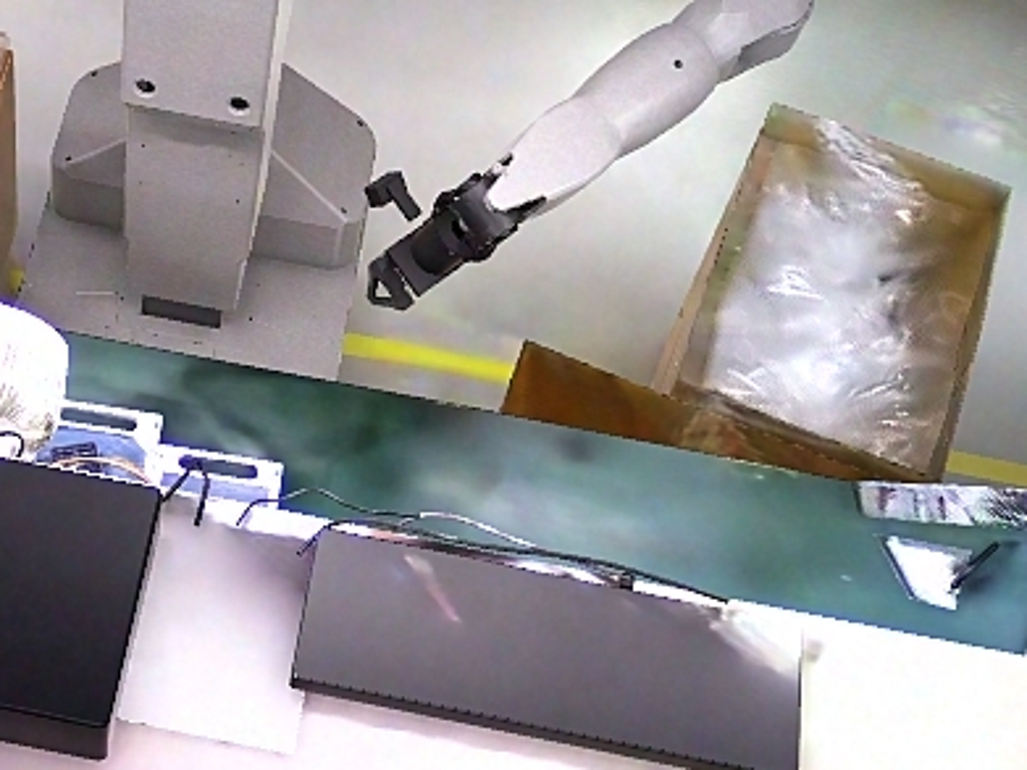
The estimated length of the dark grey slab is 0.42 metres.
